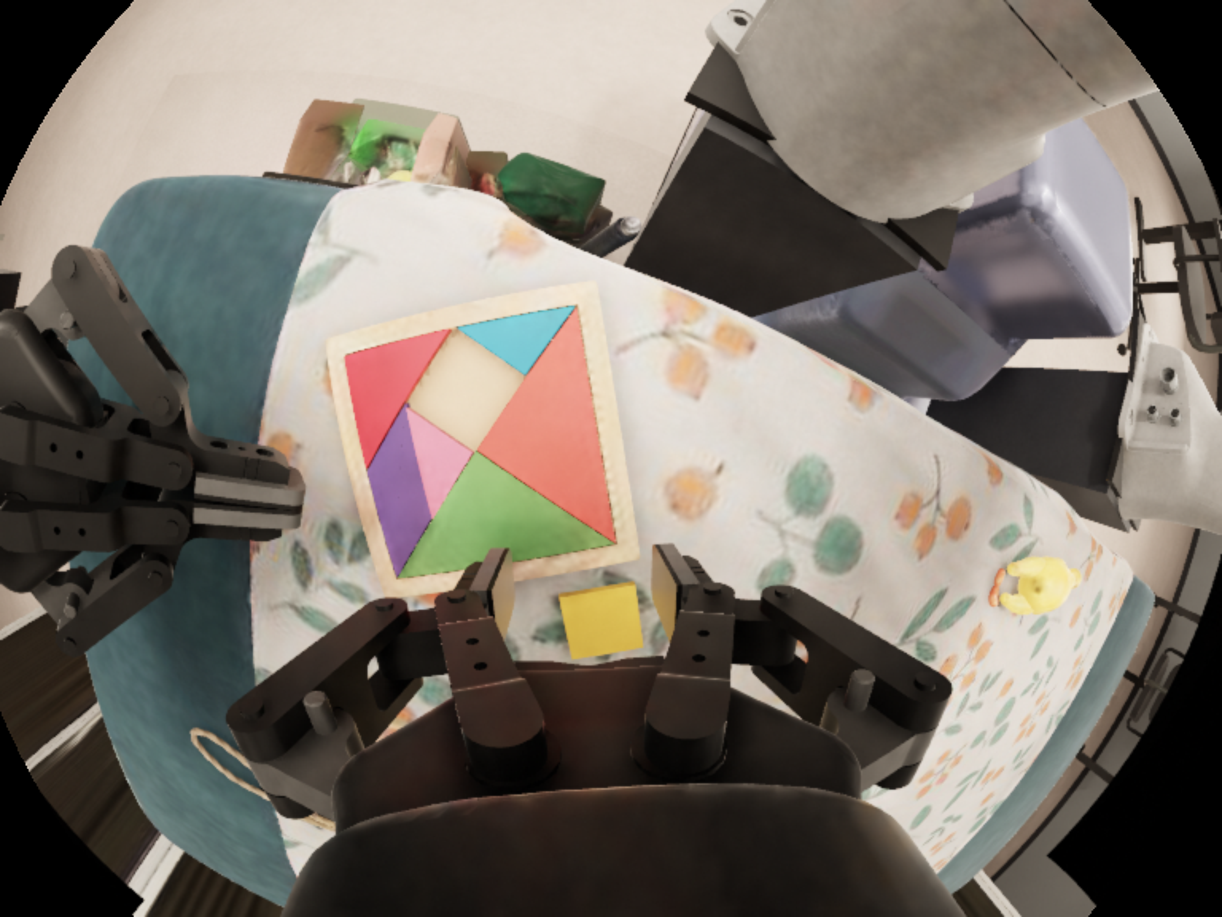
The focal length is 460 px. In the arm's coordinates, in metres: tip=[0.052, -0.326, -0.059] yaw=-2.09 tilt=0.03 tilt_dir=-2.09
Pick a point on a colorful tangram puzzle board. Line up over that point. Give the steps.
Colorful tangram puzzle board: pixel (457, 381)
Going straight down, the gripper lands at: (577, 539)
Offset right in the picture: about -0.048 m
Offset up in the picture: about 0.068 m
Picture right, in the arm's axes = (cos(yaw), sin(yaw)) = (cos(-2.09), sin(-2.09)) = (-0.496, -0.868)
Picture up, in the arm's axes = (-sin(yaw), cos(yaw)) = (0.868, -0.496)
Move = offset right * picture right + offset up * picture up = -0.048 * (-0.496, -0.868) + 0.068 * (0.868, -0.496) = (0.083, 0.008) m
Target = tip + move = (0.052, -0.326) + (0.083, 0.008) = (0.135, -0.318) m
Length of the move = sqrt(0.083^2 + 0.008^2) = 0.083 m
Lined up already (within 0.02 m)? 0.083 >= 0.02, so no
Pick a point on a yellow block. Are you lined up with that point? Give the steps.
Yellow block: pixel (595, 623)
Going straight down, the gripper lands at: (577, 539)
Offset right in the picture: about 0.007 m
Offset up in the picture: about -0.043 m
Picture right, in the arm's axes = (cos(yaw), sin(yaw)) = (cos(-2.09), sin(-2.09)) = (-0.496, -0.868)
Picture up, in the arm's axes = (-sin(yaw), cos(yaw)) = (0.868, -0.496)
Move = offset right * picture right + offset up * picture up = 0.007 * (-0.496, -0.868) + (-0.043) * (0.868, -0.496) = (-0.041, 0.015) m
Target = tip + move = (0.052, -0.326) + (-0.041, 0.015) = (0.011, -0.311) m
Length of the move = sqrt((-0.041)^2 + 0.015^2) = 0.044 m
Lined up (within 0.02 m)? 0.044 >= 0.02, so no
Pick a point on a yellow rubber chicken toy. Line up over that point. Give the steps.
Yellow rubber chicken toy: pixel (1047, 594)
Going straight down, the gripper lands at: (577, 539)
Offset right in the picture: about 0.336 m
Offset up in the picture: about -0.074 m
Picture right, in the arm's axes = (cos(yaw), sin(yaw)) = (cos(-2.09), sin(-2.09)) = (-0.496, -0.868)
Picture up, in the arm's axes = (-sin(yaw), cos(yaw)) = (0.868, -0.496)
Move = offset right * picture right + offset up * picture up = 0.336 * (-0.496, -0.868) + (-0.074) * (0.868, -0.496) = (-0.231, -0.255) m
Target = tip + move = (0.052, -0.326) + (-0.231, -0.255) = (-0.179, -0.581) m
Length of the move = sqrt((-0.231)^2 + (-0.255)^2) = 0.344 m
Lined up already (within 0.02 m)? 0.344 >= 0.02, so no
